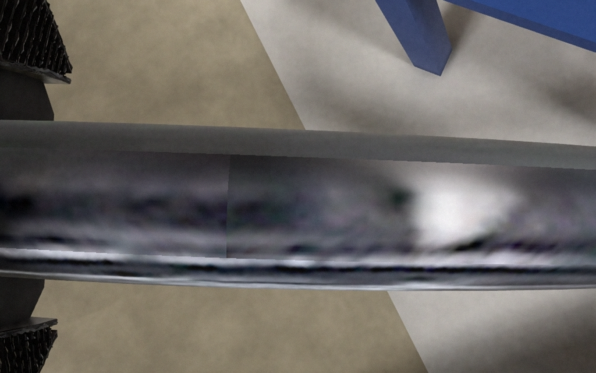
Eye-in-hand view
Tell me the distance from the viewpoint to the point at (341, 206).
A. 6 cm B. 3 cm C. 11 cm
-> C. 11 cm
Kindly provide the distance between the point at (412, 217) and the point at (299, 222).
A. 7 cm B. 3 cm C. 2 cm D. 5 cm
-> C. 2 cm
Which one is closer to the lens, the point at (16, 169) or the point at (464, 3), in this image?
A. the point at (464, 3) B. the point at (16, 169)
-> B. the point at (16, 169)
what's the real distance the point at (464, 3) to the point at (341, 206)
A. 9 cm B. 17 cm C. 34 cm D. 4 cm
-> C. 34 cm
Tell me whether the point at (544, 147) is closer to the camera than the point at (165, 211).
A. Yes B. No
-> B. No
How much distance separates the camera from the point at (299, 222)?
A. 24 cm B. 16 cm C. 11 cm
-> C. 11 cm
